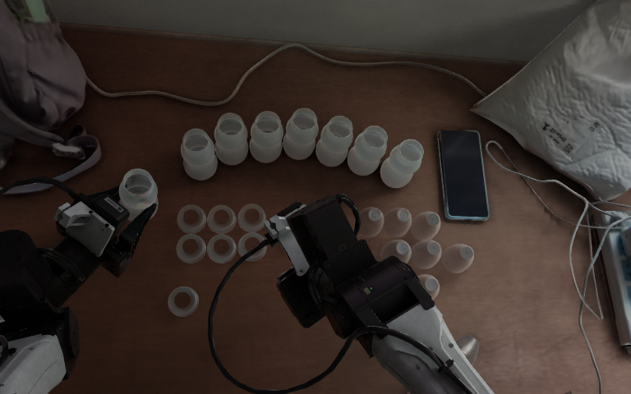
Judging by eye, the tangled white cable located at [587, 207] is 88.9 centimetres from the camera.
The photo places the white bottle located at [341, 135] at a depth of 91.2 centimetres.
The estimated depth of the point at [485, 359] from the camera is 86.2 centimetres.
From the viewpoint, the point at [420, 116] is farther than the backpack located at [25, 70] by approximately 18.4 centimetres.
The camera sees the collar ring located at [233, 247] at a depth of 85.3 centimetres.
The range from the camera to the point at [233, 368] is 81.6 centimetres.
